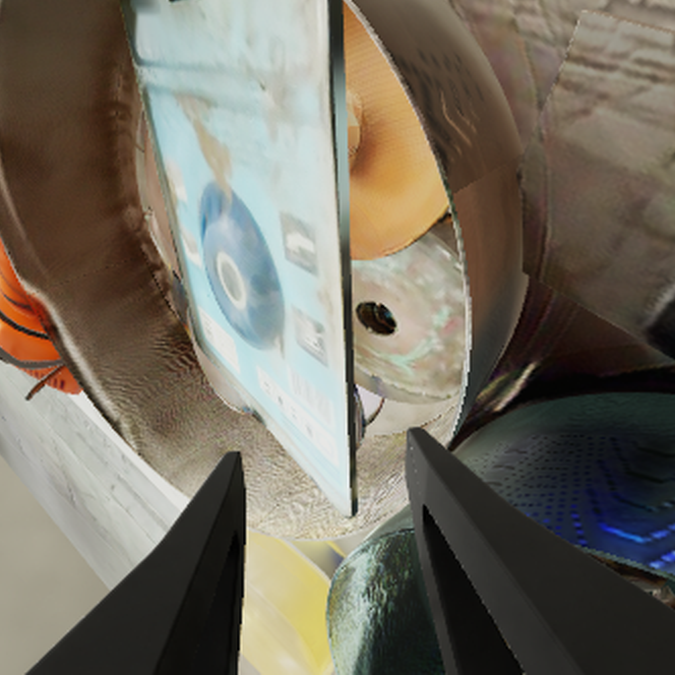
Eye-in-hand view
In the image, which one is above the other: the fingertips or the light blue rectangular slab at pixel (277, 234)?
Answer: the light blue rectangular slab at pixel (277, 234)
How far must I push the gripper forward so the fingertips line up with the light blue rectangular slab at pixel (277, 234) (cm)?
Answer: 8.5
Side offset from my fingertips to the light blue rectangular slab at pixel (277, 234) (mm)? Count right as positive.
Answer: -11
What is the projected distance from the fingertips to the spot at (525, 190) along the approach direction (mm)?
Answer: 96
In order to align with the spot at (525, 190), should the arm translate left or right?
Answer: right
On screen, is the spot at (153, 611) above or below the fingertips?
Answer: below
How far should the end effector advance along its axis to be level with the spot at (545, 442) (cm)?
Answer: 6.2
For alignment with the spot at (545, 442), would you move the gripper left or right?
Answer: right
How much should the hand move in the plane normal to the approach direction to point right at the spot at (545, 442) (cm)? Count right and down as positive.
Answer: [8.7, 5.5]
